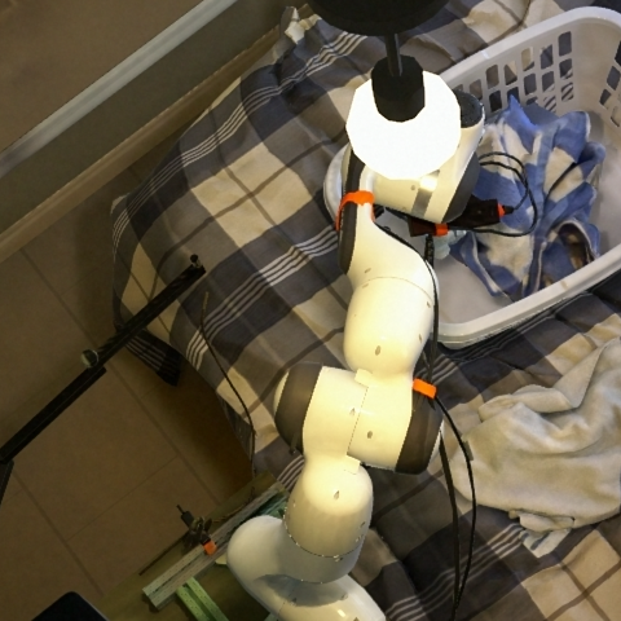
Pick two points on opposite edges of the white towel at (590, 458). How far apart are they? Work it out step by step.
Real size ~ 23.4 cm
Edge pixels: (553, 385), (618, 513)
Size in the image = sqrt((618 - 553)**2 + (513 - 385)**2) = 144 px
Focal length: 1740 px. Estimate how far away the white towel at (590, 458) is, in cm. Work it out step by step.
Depth = focal length * real size / size in the image = 1740 * 23.4 / 144 = 282.8 cm
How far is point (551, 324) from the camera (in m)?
2.93
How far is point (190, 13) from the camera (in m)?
3.62
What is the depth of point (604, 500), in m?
2.77
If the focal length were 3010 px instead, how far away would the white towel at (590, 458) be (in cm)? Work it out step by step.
Depth = focal length * real size / size in the image = 3010 * 23.4 / 144 = 489.1 cm
